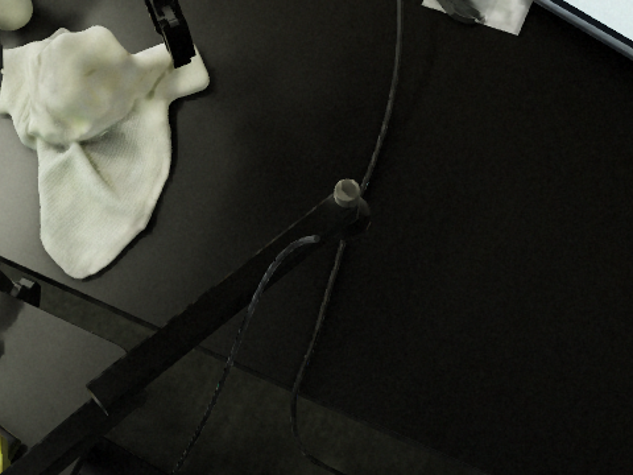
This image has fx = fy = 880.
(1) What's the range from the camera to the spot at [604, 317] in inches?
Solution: 39.4 in
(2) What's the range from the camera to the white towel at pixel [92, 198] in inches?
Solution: 41.8 in
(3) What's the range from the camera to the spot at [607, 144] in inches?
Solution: 42.7 in
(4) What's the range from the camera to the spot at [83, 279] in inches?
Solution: 41.0 in
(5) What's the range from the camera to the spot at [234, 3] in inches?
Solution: 46.7 in
